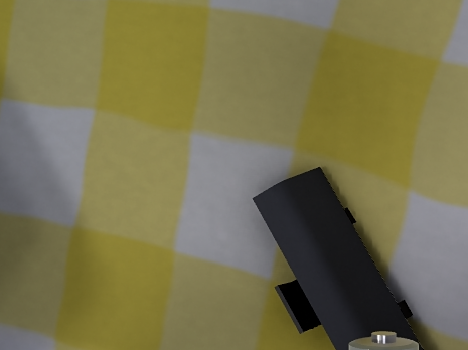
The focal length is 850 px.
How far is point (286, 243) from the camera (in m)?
0.201
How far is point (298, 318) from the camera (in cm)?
20.2
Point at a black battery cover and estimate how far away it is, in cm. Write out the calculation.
Pixel: (330, 266)
Edges: (288, 312), (373, 260)
Size in pixels = sqrt((373 - 288)^2 + (312 - 260)^2) = 100 px
Real size ≈ 2.4 cm
Distance = focal length * real size / size in pixels = 850 * 2.4 / 100 = 20.4 cm
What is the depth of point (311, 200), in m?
0.204
